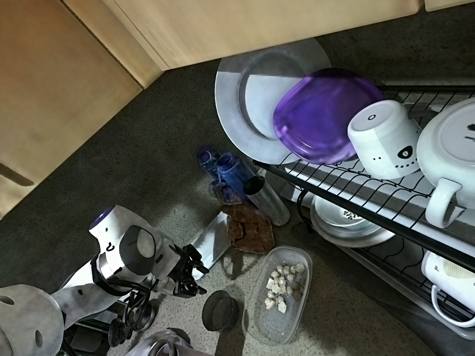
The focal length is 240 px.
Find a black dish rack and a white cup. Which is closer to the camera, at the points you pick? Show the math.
Black dish rack: at (402, 231), depth ≈ 27.1 cm
White cup: at (386, 121), depth ≈ 31.4 cm
Depths: 27.1 < 31.4
Closer: black dish rack
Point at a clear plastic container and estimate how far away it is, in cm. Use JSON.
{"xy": [279, 326], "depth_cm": 60.0}
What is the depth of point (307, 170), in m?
0.527
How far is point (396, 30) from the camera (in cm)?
39.3
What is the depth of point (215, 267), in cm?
85.1
